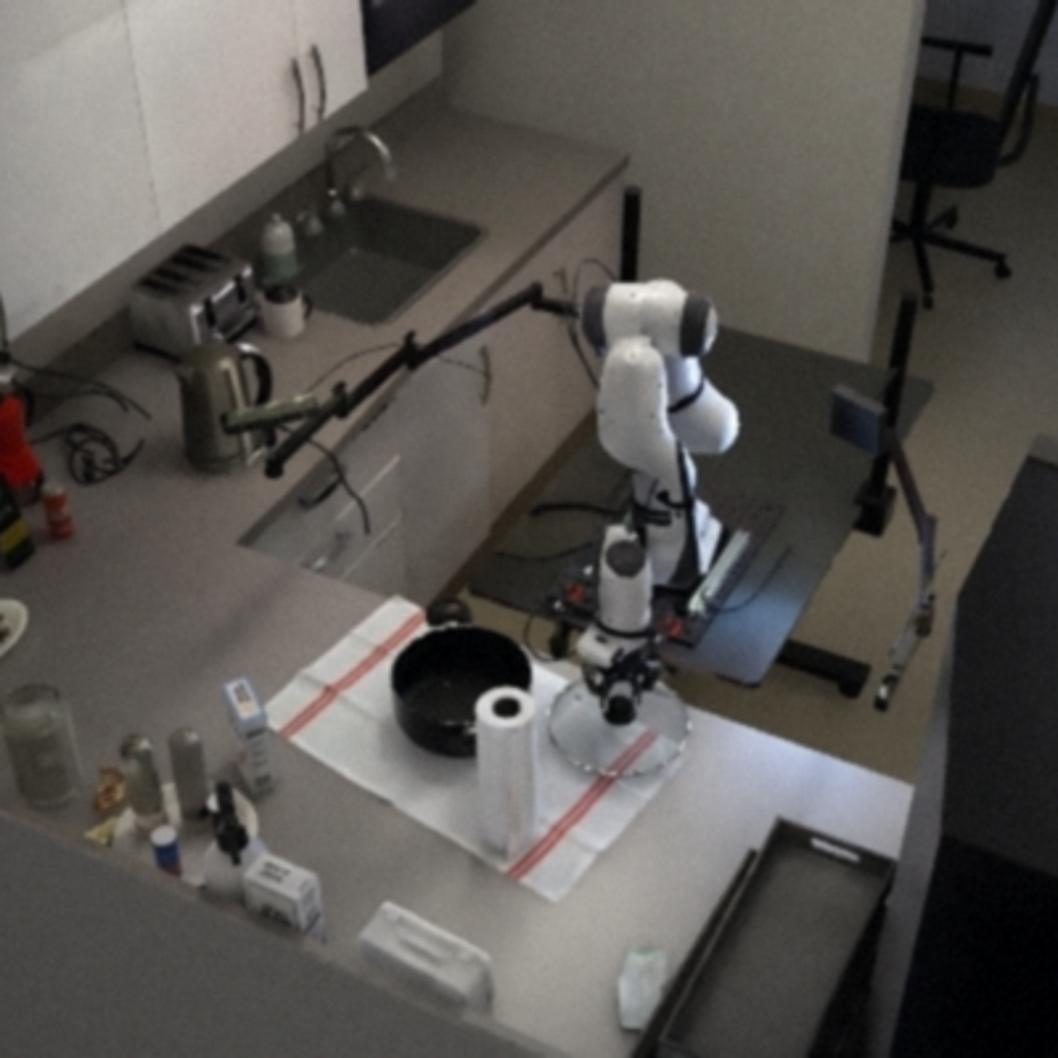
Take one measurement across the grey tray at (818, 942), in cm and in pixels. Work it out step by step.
Physical size: about 20.7 cm
Edge pixels: (718, 928), (844, 991)
Size in pixels = sqrt((844 - 718)^2 + (991 - 928)^2) = 141 px
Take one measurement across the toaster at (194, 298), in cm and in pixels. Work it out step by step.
Physical size: about 28.1 cm
Edge pixels: (132, 319), (253, 279)
Size in pixels = sqrt((253 - 132)^2 + (319 - 279)^2) = 127 px
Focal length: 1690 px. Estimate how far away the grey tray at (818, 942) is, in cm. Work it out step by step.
Distance = focal length * physical size / size in pixels = 1690 * 20.7 / 141 = 248.1 cm
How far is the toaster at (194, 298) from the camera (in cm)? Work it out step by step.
Distance = focal length * physical size / size in pixels = 1690 * 28.1 / 127 = 373.9 cm
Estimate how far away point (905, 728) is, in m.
4.182
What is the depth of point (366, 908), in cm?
264.4
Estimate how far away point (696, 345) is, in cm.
264.8
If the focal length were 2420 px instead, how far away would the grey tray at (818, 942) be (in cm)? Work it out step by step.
Distance = focal length * physical size / size in pixels = 2420 * 20.7 / 141 = 355.3 cm
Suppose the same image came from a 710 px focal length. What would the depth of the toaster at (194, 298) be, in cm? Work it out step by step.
Distance = focal length * physical size / size in pixels = 710 * 28.1 / 127 = 157.1 cm
